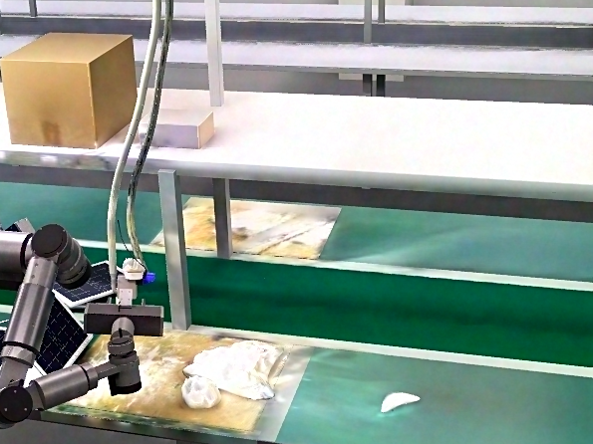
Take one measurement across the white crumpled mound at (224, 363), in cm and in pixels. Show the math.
Actual size ~ 17.9 cm
Endpoints: (194, 357), (269, 373)
Size in the image = sqrt((269 - 194)**2 + (373 - 357)**2) = 77 px
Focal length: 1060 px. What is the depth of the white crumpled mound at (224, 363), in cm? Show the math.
Distance = focal length * actual size / size in the image = 1060 * 17.9 / 77 = 246.4 cm
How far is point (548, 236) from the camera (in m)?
2.91
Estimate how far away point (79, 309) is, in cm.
266.4
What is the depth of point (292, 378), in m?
2.31
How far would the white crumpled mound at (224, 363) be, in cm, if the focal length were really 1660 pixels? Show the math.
Distance = focal length * actual size / size in the image = 1660 * 17.9 / 77 = 385.9 cm
